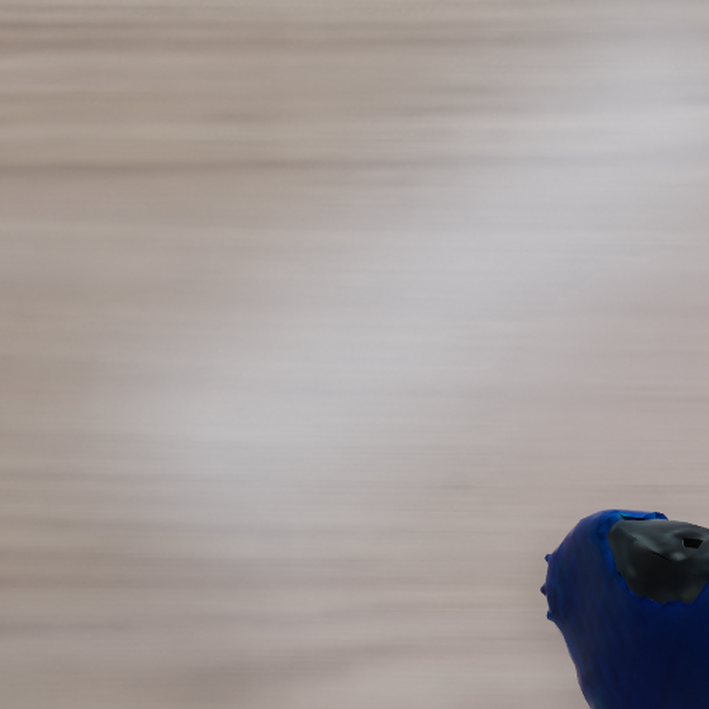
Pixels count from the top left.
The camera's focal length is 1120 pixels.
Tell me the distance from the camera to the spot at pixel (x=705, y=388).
About 17.5 centimetres.
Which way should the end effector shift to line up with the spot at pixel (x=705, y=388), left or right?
Right.
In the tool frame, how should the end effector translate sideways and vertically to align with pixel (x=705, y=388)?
Right by 8.6 centimetres, then down by 1.1 centimetres.
